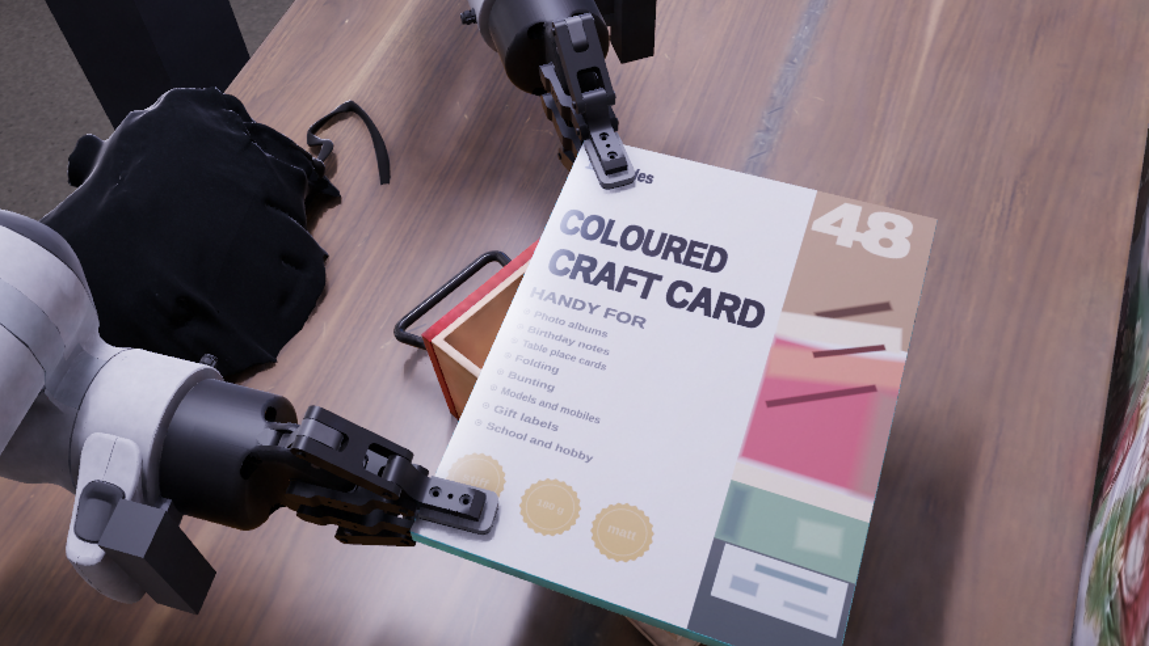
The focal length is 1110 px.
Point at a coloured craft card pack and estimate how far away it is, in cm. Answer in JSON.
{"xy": [743, 451], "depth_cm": 57.4}
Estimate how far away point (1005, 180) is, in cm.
83.7
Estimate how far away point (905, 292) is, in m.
0.618
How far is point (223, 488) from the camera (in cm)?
56.8
